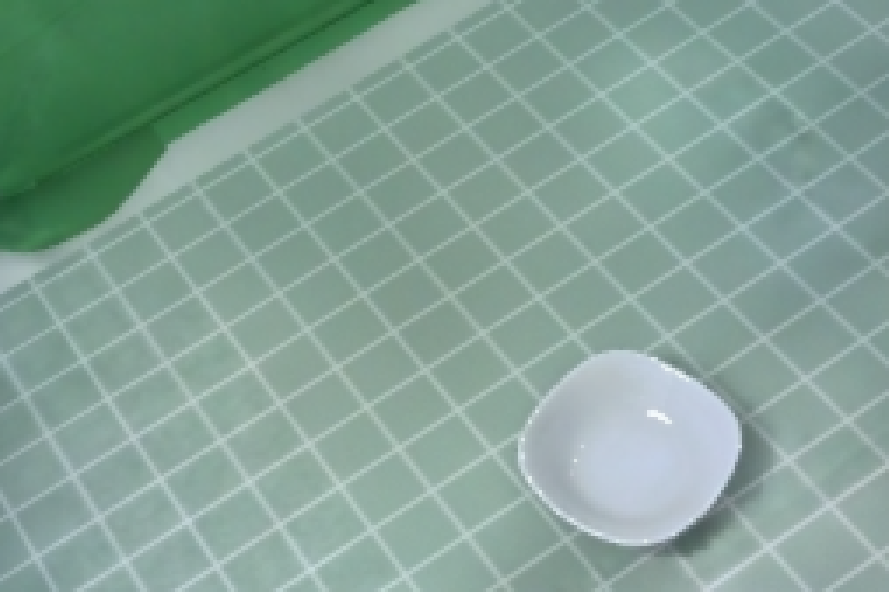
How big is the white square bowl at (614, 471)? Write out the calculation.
Physical span ≈ 12.7 cm
Opposite edges: (546, 393), (713, 505)
Apparent span = √((713 − 546)² + (505 − 393)²) = 201 px
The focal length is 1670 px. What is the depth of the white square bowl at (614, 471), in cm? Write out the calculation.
Distance = focal length × physical span ÷ apparent span = 1670 × 12.7 ÷ 201 = 105.5 cm
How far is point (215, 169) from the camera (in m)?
1.272
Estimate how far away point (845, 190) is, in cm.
116.0
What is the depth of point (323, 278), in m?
1.194
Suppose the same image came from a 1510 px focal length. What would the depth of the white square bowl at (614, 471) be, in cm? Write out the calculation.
Distance = focal length × physical span ÷ apparent span = 1510 × 12.7 ÷ 201 = 95.4 cm
